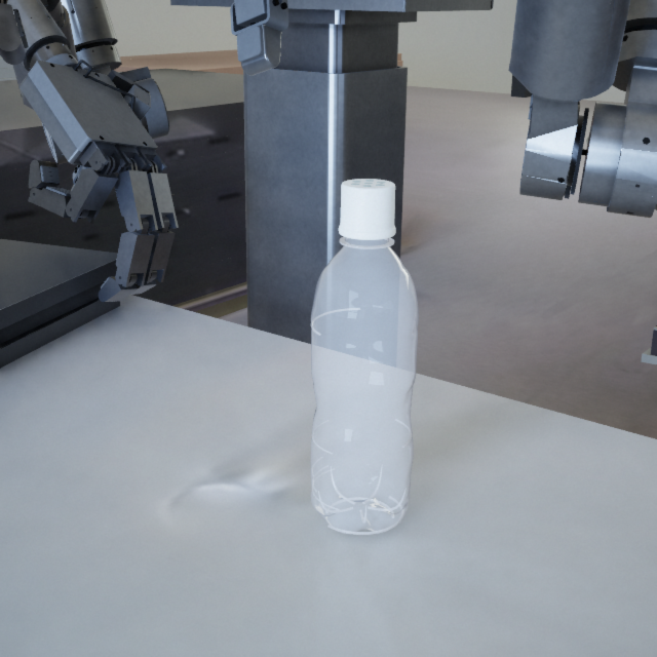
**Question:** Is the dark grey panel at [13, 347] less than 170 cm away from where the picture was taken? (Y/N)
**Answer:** Y.

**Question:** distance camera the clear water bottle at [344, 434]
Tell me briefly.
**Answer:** Approximately 56.6 cm.

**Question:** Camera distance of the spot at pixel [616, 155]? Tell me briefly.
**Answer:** About 67.9 cm from the camera.

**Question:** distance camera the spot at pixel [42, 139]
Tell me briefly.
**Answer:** Estimated at 274.9 cm.

